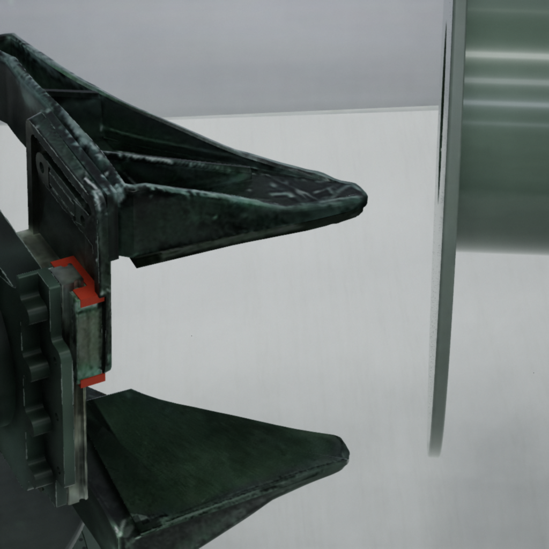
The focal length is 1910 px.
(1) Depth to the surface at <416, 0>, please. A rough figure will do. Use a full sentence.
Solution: Judging by eye, the surface at <416, 0> is 97cm from the camera.
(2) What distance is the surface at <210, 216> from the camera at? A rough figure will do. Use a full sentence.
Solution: From the viewpoint of this photo, the surface at <210, 216> is 52cm away.
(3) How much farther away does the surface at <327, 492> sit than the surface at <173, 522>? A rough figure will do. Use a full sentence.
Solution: The surface at <327, 492> sits deeper in the scene than the surface at <173, 522>, by 17cm.
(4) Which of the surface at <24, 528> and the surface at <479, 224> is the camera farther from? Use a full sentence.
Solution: As for the surface at <24, 528> and the surface at <479, 224>, the farther away is the surface at <24, 528>.
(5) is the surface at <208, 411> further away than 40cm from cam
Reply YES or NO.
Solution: YES
